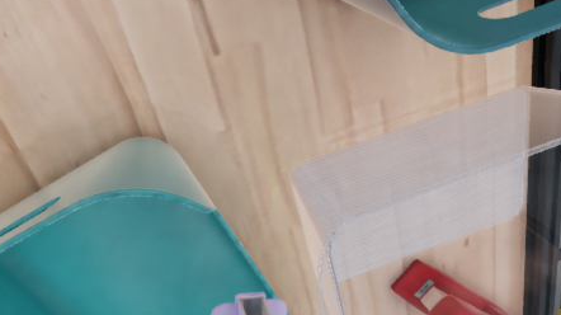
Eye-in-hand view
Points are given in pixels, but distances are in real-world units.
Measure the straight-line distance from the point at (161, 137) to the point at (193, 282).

About 129 millimetres.

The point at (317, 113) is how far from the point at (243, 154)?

About 64 millimetres.

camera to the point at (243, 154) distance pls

About 308 millimetres.

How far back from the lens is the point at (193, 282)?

About 337 millimetres.

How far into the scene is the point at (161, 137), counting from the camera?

About 285 millimetres.

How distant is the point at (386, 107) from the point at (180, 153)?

About 161 millimetres.

